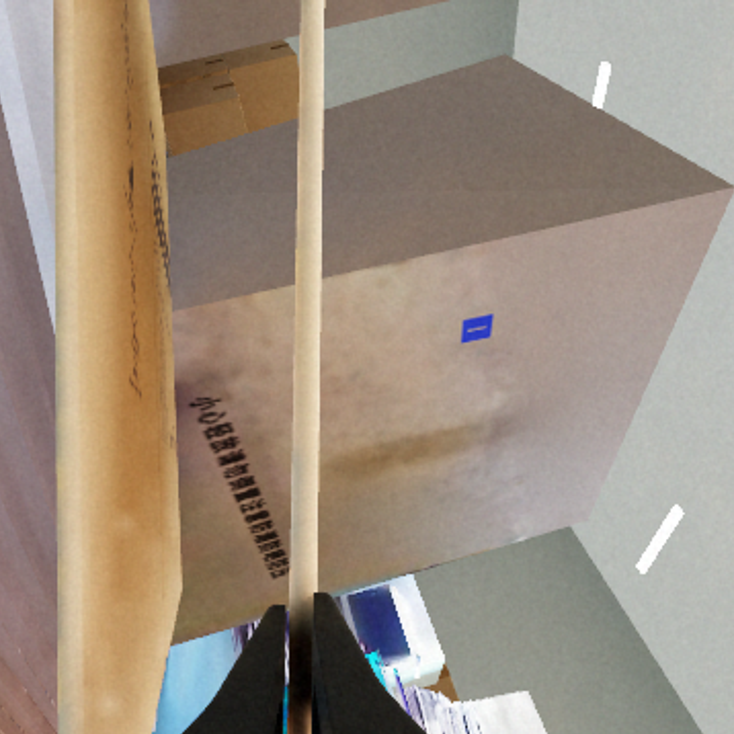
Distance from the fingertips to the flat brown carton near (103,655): 5.5 centimeters.
